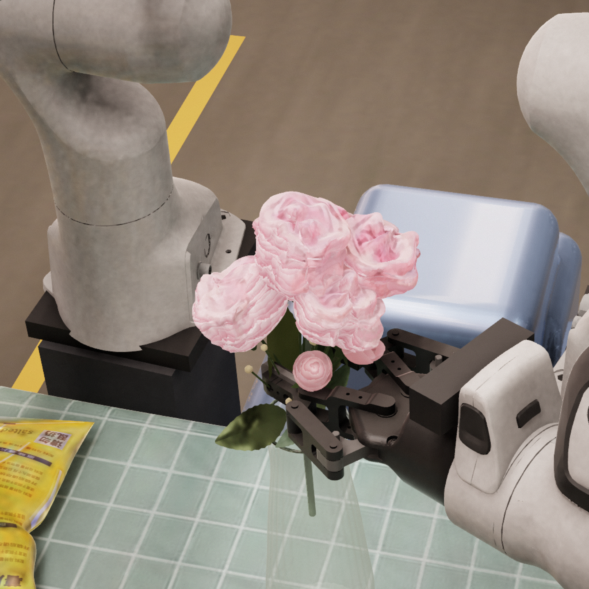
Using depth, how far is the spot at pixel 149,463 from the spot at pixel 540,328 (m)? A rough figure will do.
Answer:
Roughly 0.4 m.
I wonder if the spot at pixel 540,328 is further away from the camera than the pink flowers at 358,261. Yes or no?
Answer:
Yes.
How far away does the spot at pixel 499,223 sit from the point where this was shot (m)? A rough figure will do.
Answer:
Roughly 1.6 m.
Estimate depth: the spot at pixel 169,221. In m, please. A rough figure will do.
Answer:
Roughly 1.5 m.
